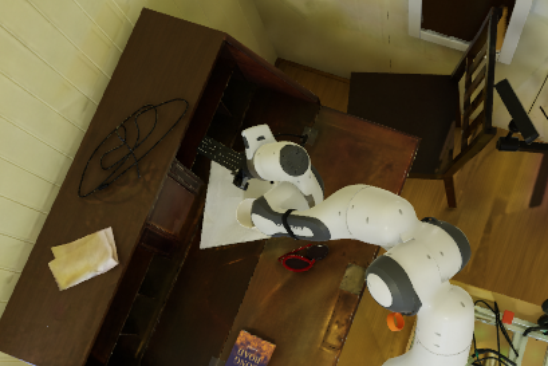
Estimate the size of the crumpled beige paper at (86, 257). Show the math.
Real size ≈ 18.3 cm
Opposite edges: (51, 270), (115, 248)
Apparent size = √((115 - 51)² + (270 - 248)²) = 68 px
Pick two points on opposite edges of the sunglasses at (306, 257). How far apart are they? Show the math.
Real size ≈ 13.8 cm
Opposite edges: (284, 266), (328, 249)
Apparent size = √((328 - 284)² + (266 - 249)²) = 47 px
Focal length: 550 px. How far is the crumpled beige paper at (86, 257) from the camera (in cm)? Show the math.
Depth = focal length · real size / apparent size = 550 · 18.3 / 68 = 148.0 cm
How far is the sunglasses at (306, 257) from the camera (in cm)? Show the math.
Depth = focal length · real size / apparent size = 550 · 13.8 / 47 = 161.5 cm
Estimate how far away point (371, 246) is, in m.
1.631
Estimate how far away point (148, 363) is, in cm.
162.3
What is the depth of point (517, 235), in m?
2.401
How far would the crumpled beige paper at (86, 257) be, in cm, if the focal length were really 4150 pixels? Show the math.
Depth = focal length · real size / apparent size = 4150 · 18.3 / 68 = 1116.8 cm
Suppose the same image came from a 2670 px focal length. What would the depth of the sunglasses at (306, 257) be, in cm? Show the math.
Depth = focal length · real size / apparent size = 2670 · 13.8 / 47 = 784.0 cm
